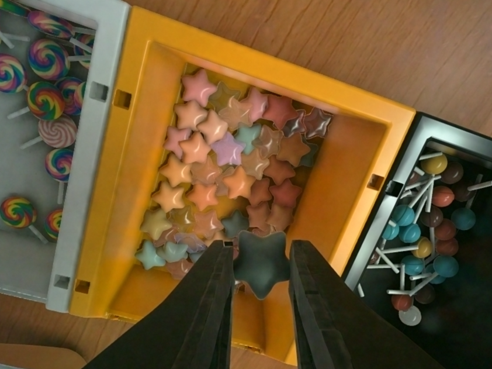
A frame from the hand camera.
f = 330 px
Depth-wise, along the approach, the teal lollipop seen at (x=464, y=216) lies in front of the fingers by 4.2 in.
The teal lollipop seen at (x=464, y=216) lies to the gripper's right.
The lateral shift required before the jaws line up with the translucent peach star seen at (x=233, y=112) is 0.6 in to the left.
